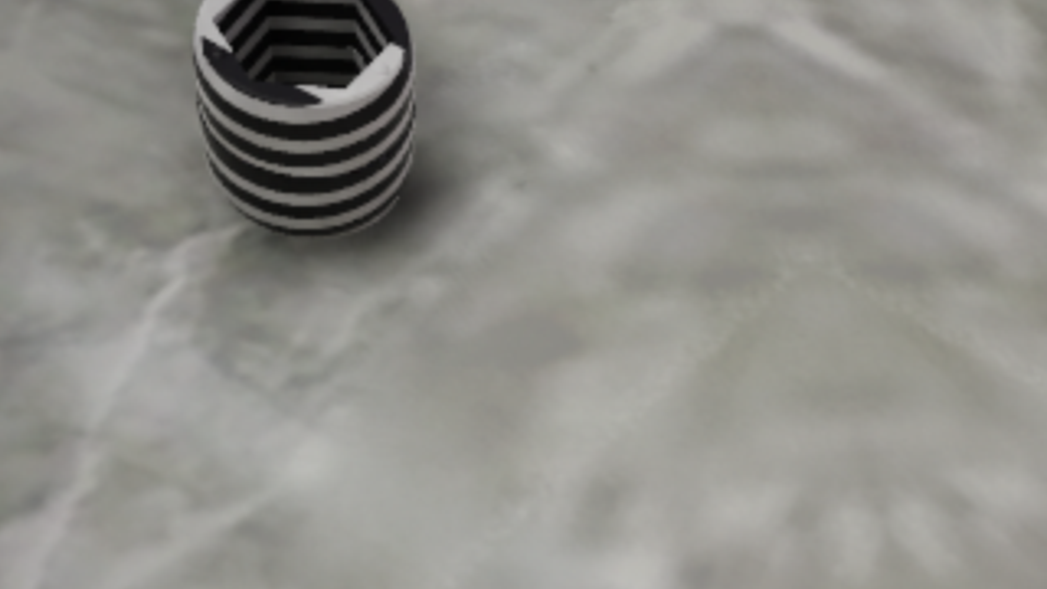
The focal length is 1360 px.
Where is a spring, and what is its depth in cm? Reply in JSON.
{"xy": [279, 148], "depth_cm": 14.0}
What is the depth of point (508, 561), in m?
0.140
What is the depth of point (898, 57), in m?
0.190
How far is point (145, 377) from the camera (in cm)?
14.2
